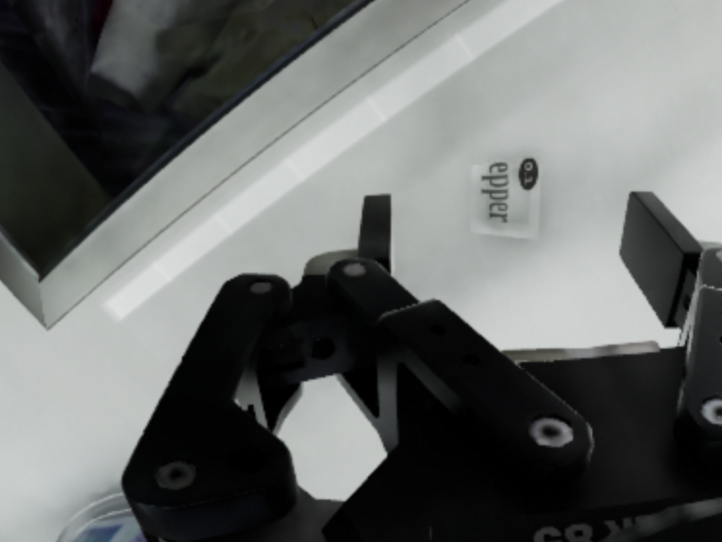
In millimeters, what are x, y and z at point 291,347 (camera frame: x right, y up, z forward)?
(-14, -15, 122)

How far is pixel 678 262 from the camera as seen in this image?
0.421 feet

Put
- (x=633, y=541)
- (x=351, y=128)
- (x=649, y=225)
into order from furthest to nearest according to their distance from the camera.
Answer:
(x=351, y=128) > (x=649, y=225) > (x=633, y=541)

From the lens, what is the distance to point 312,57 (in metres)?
0.17

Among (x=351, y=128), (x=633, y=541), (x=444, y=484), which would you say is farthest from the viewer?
(x=351, y=128)

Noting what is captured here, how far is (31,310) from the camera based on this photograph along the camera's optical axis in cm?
22.2

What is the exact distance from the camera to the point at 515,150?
0.598 feet

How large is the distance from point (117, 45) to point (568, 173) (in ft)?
0.93

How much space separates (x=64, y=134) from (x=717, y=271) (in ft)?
1.30

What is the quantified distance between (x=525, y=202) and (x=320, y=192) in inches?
2.57

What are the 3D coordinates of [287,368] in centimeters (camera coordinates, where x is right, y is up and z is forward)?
(-1.5, -2.0, 12.2)

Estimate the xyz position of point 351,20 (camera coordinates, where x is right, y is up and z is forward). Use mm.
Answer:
(-3, 71, 164)

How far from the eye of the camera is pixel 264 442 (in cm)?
8.2

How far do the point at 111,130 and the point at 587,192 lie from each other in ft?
1.20

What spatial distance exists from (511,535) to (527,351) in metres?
0.04

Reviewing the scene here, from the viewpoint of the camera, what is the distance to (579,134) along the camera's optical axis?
0.18m

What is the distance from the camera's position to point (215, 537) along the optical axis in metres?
0.08

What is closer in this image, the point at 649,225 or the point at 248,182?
the point at 649,225

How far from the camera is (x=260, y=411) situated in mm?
106

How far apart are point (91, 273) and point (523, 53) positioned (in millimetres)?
167

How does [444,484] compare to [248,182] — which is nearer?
[444,484]

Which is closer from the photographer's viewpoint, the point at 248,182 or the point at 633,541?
the point at 633,541

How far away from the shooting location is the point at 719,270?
0.11m
